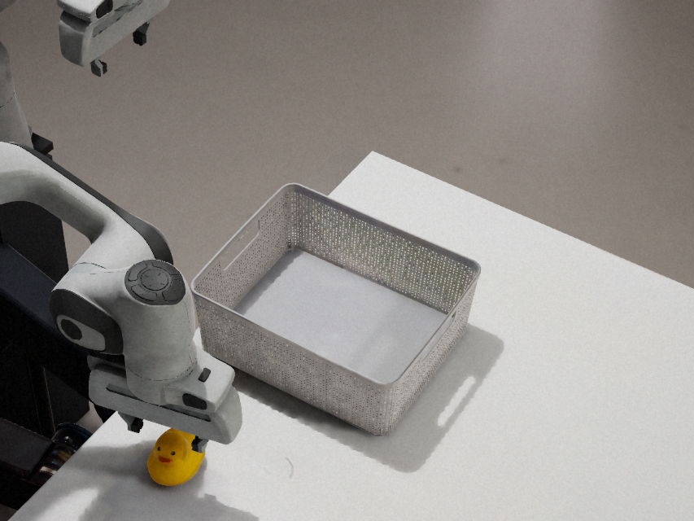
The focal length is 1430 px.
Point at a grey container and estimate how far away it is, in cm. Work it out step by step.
Position in the image: (301, 304)
Edge pixels: (221, 248), (445, 358)
Apparent span = √((445 - 221)² + (358 - 248)²) = 250 px
Physical span ≈ 36.3 cm
Distance = focal length · physical span / apparent span = 1430 · 36.3 / 250 = 207.6 cm
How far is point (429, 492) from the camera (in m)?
1.932
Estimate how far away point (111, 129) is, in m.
3.624
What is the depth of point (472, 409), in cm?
204.2
